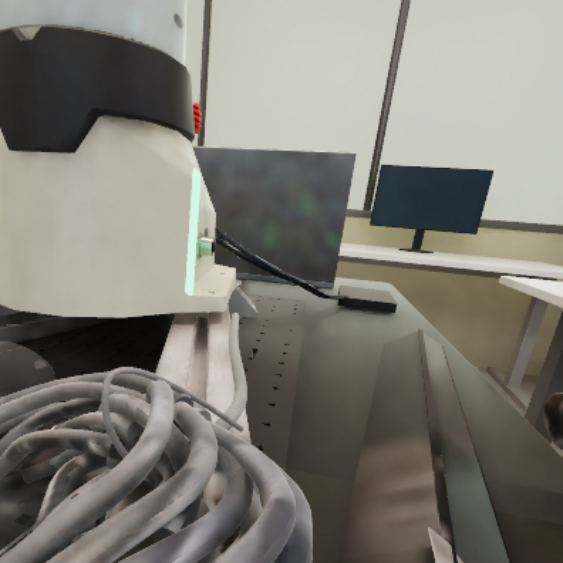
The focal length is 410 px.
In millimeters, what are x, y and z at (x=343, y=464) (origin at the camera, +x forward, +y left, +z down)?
(208, -32, 97)

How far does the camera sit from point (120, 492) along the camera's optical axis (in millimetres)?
60

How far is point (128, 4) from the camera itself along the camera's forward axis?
0.216 m

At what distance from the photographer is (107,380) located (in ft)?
0.306

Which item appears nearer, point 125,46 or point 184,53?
point 125,46

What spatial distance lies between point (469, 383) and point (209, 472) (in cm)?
33.7

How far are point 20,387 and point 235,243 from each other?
254mm

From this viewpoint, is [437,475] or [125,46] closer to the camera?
[437,475]

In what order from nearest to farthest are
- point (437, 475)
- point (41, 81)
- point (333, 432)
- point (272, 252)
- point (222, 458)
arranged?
point (222, 458), point (437, 475), point (41, 81), point (333, 432), point (272, 252)

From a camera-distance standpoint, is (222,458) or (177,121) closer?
(222,458)

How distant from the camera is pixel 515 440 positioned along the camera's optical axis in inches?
10.41

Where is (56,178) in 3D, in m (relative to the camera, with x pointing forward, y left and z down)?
(0.210, 0.119, -0.053)

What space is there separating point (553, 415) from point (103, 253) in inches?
9.27

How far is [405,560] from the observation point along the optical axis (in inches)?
5.29

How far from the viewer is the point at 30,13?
0.665 feet

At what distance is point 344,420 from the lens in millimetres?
259

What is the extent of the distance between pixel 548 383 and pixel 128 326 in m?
1.375

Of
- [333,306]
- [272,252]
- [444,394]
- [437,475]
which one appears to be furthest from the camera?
[272,252]

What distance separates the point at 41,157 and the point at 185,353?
128 millimetres

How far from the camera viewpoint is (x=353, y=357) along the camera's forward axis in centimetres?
38.8

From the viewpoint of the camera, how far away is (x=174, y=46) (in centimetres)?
24.5

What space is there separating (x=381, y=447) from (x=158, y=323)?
24.6 cm

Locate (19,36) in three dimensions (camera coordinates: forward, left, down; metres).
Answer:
(0.201, 0.128, -0.117)
